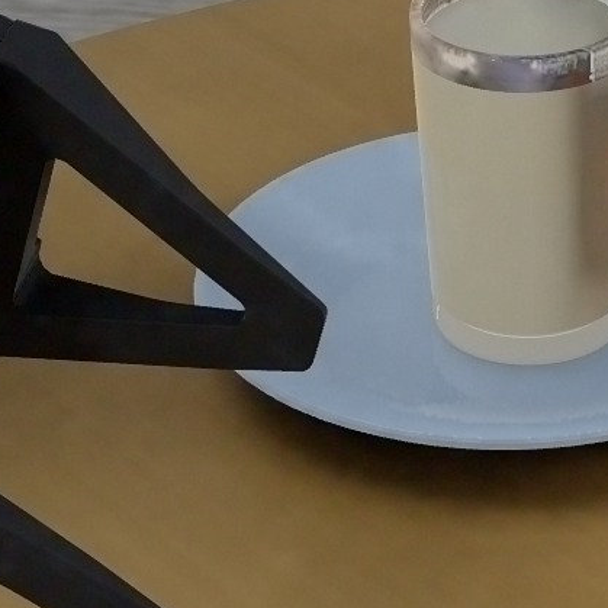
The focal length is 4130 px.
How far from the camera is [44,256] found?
1071 millimetres

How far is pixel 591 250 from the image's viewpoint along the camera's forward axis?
991 mm

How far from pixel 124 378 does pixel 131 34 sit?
189 millimetres

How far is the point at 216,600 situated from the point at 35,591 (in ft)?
0.82

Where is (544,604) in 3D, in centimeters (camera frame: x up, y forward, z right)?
(-6.7, 92.6, 5.4)

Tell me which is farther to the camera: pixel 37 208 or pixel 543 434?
pixel 543 434

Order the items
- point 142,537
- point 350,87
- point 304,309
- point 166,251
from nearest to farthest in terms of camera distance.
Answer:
point 304,309 → point 142,537 → point 166,251 → point 350,87

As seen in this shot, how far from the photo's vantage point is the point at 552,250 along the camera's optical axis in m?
0.99

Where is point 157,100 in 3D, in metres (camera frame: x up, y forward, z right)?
(0.056, 1.144, -0.041)

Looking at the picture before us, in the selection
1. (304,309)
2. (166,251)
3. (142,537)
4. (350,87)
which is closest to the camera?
(304,309)

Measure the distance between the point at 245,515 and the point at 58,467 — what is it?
0.05 m

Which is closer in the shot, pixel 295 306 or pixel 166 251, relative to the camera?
pixel 295 306

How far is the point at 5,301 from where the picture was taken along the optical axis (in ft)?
2.60

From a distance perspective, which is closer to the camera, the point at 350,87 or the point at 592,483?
the point at 592,483

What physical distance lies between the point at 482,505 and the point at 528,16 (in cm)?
12.2

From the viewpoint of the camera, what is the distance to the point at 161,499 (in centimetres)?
96.9

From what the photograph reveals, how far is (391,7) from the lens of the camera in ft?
3.90

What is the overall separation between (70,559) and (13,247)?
0.12 metres

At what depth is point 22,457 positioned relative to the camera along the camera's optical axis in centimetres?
98.7

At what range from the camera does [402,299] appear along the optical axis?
1.04m

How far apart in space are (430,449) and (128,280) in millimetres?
113

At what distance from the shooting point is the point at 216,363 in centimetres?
78.4

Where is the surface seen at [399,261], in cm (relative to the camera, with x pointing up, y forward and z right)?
(1.1, 105.2, 2.4)
